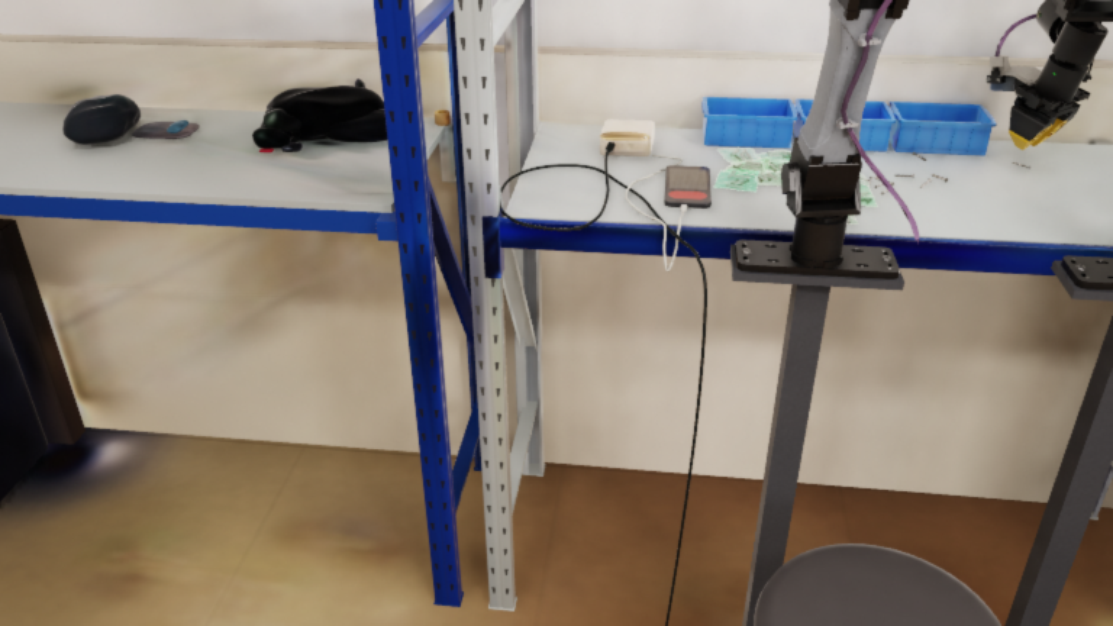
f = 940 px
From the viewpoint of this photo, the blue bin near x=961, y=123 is 1.51 meters away.
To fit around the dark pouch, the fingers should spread 0.12 meters.
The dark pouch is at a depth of 1.56 meters.
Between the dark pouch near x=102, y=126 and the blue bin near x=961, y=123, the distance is 1.41 meters.
